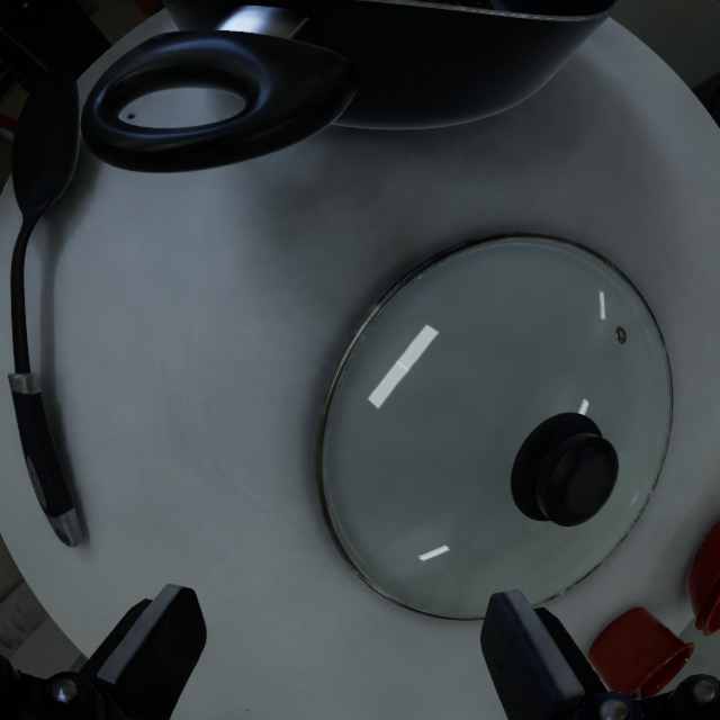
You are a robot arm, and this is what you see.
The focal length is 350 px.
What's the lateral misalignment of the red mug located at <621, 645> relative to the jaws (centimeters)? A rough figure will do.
24 centimeters right

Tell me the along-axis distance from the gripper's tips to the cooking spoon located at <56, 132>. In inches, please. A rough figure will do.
approx. 3 inches

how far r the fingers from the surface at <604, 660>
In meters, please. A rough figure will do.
approx. 0.33 meters

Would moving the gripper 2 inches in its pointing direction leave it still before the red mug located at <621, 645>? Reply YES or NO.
YES

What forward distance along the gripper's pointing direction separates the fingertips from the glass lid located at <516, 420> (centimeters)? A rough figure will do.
approx. 8 centimeters

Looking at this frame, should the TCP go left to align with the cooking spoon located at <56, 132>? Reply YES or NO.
YES

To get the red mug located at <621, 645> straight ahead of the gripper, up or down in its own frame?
down

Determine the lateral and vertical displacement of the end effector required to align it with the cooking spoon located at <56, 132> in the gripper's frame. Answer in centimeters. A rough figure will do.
21 centimeters left, 22 centimeters up

